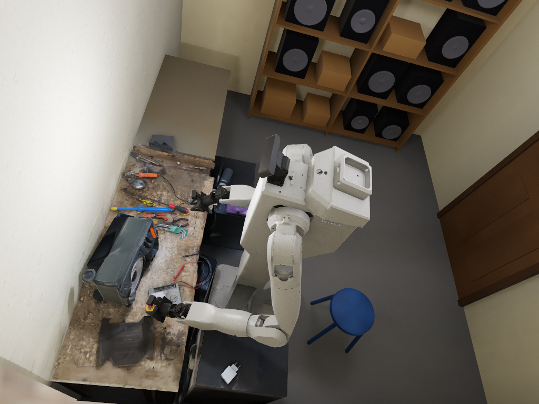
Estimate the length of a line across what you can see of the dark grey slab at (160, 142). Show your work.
Real span ≈ 14.3 cm
Edges: (151, 142), (174, 143)
Span in pixels = √((174 - 151)² + (143 - 142)²) = 23 px
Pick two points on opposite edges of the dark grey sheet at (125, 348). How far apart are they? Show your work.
Real span ≈ 19.4 cm
Edges: (124, 323), (126, 366)
Span in pixels = √((126 - 124)² + (366 - 323)²) = 43 px
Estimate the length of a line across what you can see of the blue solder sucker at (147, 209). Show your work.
Real span ≈ 32.4 cm
Edges: (110, 209), (170, 209)
Span in pixels = 170 - 110 = 60 px
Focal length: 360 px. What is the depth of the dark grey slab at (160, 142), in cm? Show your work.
Depth = focal length · real span / span in pixels = 360 · 14.3 / 23 = 223.8 cm
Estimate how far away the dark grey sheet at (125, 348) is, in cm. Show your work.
Depth = focal length · real span / span in pixels = 360 · 19.4 / 43 = 162.4 cm
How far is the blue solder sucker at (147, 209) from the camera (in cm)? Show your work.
Depth = focal length · real span / span in pixels = 360 · 32.4 / 60 = 194.4 cm
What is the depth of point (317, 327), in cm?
277.0
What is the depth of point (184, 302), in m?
1.622
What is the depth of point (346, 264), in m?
3.136
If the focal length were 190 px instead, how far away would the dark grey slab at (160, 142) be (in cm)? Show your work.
Depth = focal length · real span / span in pixels = 190 · 14.3 / 23 = 118.1 cm
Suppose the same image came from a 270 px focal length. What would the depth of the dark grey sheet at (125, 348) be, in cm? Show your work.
Depth = focal length · real span / span in pixels = 270 · 19.4 / 43 = 121.8 cm
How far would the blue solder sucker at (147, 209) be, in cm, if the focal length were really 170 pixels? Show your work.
Depth = focal length · real span / span in pixels = 170 · 32.4 / 60 = 91.8 cm
